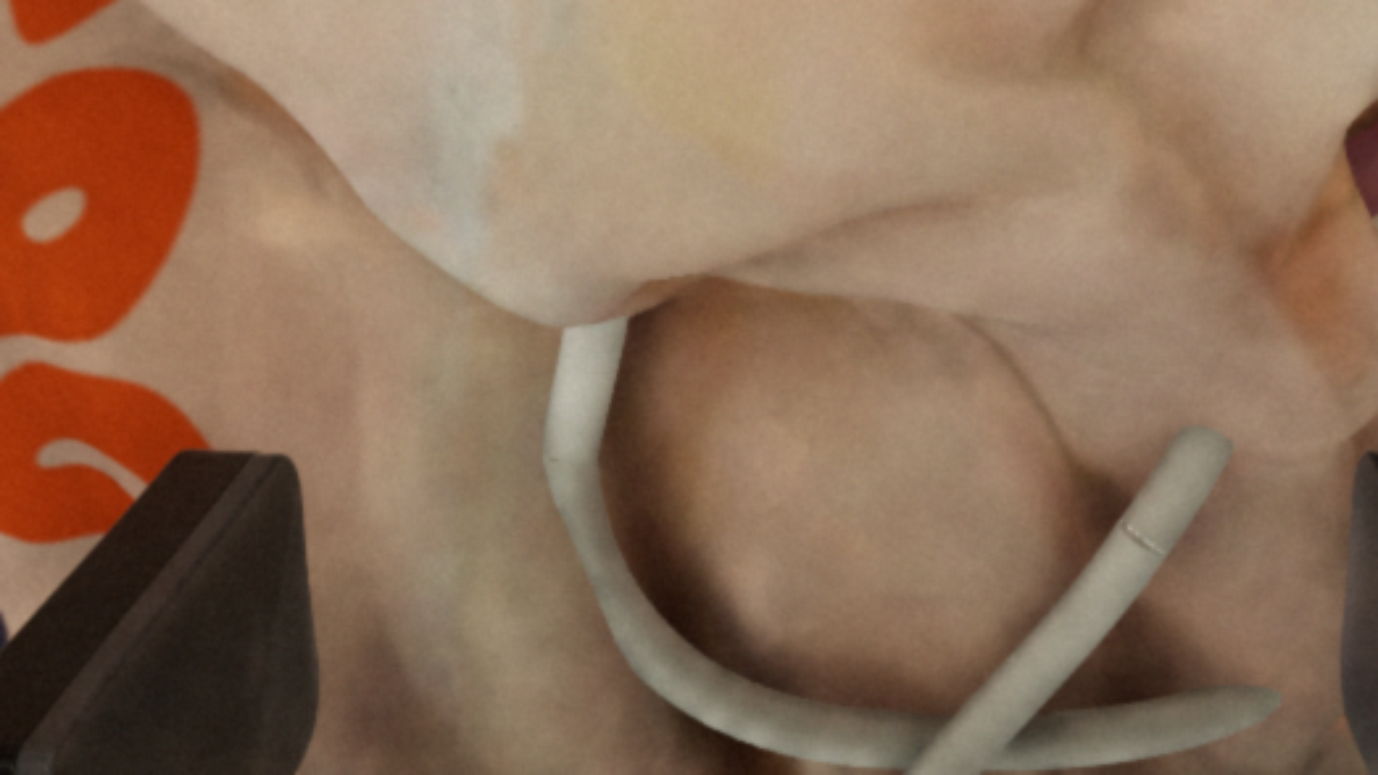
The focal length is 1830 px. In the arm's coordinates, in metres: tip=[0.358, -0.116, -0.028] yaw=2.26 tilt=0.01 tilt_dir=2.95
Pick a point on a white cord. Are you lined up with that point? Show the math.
White cord: pixel (717, 705)
Where the gripper would land: (842, 340)
Error right in the picture ≈ -0.012 m
Error up in the picture ≈ -0.035 m
Picture right, in the arm's axes = (cos(yaw), sin(yaw)) = (cos(2.26), sin(2.26)) = (-0.636, 0.772)
Picture up, in the arm's axes = (-sin(yaw), cos(yaw)) = (-0.772, -0.636)
Move = error right × picture right + error up × picture up = -0.012 × (-0.636, 0.772) + (-0.035) × (-0.772, -0.636) = (0.035, 0.013) m
Goal = tip + move = (0.358, -0.116) + (0.035, 0.013) = (0.393, -0.103) m
Length of the move = √(0.035² + 0.013²) = 0.037 m
Lined up (within 0.02 m)? 0.037 ≥ 0.02, so no
